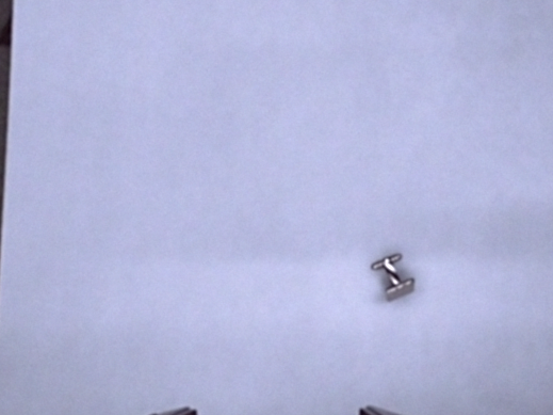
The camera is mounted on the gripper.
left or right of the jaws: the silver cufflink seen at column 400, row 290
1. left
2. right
2. right

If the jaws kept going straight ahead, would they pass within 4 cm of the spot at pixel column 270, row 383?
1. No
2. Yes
1. No

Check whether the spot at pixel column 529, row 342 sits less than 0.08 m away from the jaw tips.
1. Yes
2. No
2. No

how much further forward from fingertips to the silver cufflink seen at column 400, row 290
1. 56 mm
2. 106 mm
2. 106 mm

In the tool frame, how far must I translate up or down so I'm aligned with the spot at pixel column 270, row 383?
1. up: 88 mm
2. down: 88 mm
2. down: 88 mm

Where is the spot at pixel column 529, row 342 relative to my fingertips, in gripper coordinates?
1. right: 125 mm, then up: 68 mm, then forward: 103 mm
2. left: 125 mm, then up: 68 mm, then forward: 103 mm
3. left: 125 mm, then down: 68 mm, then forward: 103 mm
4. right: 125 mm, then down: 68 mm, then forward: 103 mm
4. right: 125 mm, then down: 68 mm, then forward: 103 mm

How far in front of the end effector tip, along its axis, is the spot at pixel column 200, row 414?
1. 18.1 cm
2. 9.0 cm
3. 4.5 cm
2. 9.0 cm

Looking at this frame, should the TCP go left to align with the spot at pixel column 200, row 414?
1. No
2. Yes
2. Yes

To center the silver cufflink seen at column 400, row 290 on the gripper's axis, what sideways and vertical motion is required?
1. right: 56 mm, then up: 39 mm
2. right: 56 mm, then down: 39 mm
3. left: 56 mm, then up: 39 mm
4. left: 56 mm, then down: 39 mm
2. right: 56 mm, then down: 39 mm

